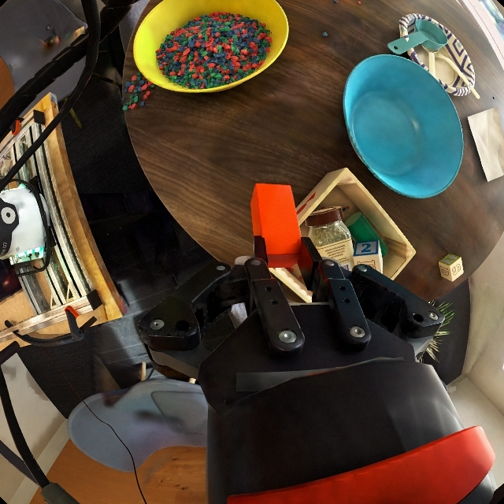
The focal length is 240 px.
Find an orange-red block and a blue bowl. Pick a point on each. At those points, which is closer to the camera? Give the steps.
Orange-red block: at (286, 229), depth ≈ 17.0 cm
Blue bowl: at (385, 124), depth ≈ 26.1 cm
Depths: 17.0 < 26.1
Closer: orange-red block
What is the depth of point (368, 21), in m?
0.222
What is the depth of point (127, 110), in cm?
26.2
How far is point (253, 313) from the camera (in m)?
0.099
